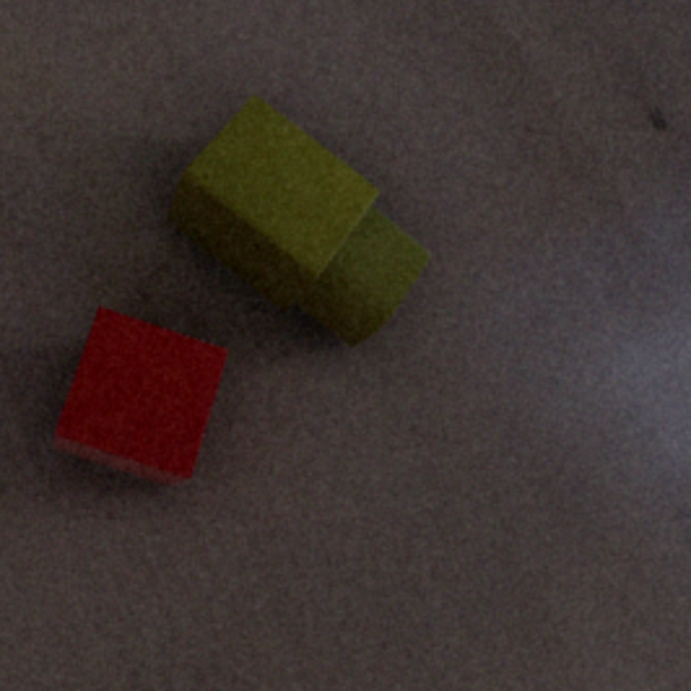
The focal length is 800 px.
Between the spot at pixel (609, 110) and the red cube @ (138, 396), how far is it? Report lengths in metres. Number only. 0.206
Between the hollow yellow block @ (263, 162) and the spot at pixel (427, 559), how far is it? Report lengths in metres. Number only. 0.114
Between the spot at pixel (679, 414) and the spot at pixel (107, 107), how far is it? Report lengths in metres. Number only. 0.208
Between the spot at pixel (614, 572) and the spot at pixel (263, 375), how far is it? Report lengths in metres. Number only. 0.125
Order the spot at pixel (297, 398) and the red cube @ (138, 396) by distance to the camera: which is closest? red cube @ (138, 396)
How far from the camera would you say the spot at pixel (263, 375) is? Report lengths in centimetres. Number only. 21.0
